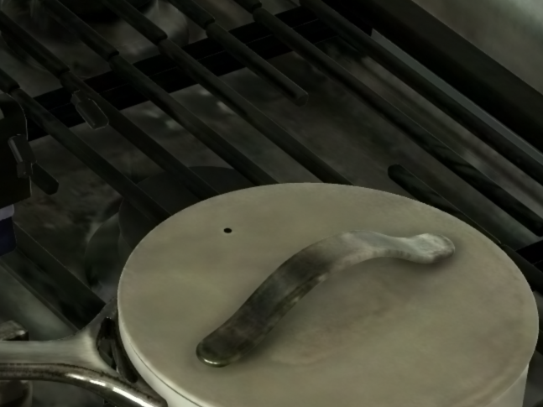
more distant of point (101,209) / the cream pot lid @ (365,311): point (101,209)
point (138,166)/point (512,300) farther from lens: point (138,166)
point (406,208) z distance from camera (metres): 1.8
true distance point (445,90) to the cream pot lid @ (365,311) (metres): 0.5
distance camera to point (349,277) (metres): 1.7
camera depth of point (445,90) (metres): 2.2
